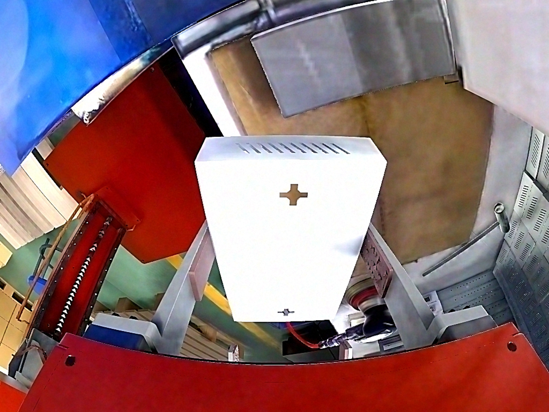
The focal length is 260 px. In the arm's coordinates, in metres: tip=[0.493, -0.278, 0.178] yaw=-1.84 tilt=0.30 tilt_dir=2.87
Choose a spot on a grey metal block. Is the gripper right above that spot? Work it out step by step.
Grey metal block: pixel (365, 33)
Where the gripper would land: (282, 136)
Gap right in the picture ≈ 0.062 m
Gap up in the picture ≈ 0.116 m
Picture right, in the arm's axes = (cos(yaw), sin(yaw)) = (cos(-1.84), sin(-1.84)) = (-0.266, -0.964)
Picture up, in the arm's axes = (-sin(yaw), cos(yaw)) = (0.964, -0.266)
Move = gap right * picture right + gap up * picture up = 0.062 * (-0.266, -0.964) + 0.116 * (0.964, -0.266) = (0.095, -0.091) m
Target = tip + move = (0.493, -0.278) + (0.095, -0.091) = (0.588, -0.369) m
Length of the move = sqrt(0.095^2 + (-0.091)^2) = 0.132 m
Lined up (within 0.02 m)? 0.132 >= 0.02, so no
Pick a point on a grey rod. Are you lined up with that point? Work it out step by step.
Grey rod: pixel (502, 218)
Where the gripper would land: (282, 136)
Gap right in the picture ≈ 0.388 m
Gap up in the picture ≈ -0.113 m
Picture right, in the arm's axes = (cos(yaw), sin(yaw)) = (cos(-1.84), sin(-1.84)) = (-0.266, -0.964)
Picture up, in the arm's axes = (-sin(yaw), cos(yaw)) = (0.964, -0.266)
Move = gap right * picture right + gap up * picture up = 0.388 * (-0.266, -0.964) + (-0.113) * (0.964, -0.266) = (-0.212, -0.344) m
Target = tip + move = (0.493, -0.278) + (-0.212, -0.344) = (0.281, -0.622) m
Length of the move = sqrt((-0.212)^2 + (-0.344)^2) = 0.404 m
Lined up (within 0.02 m)? 0.404 >= 0.02, so no
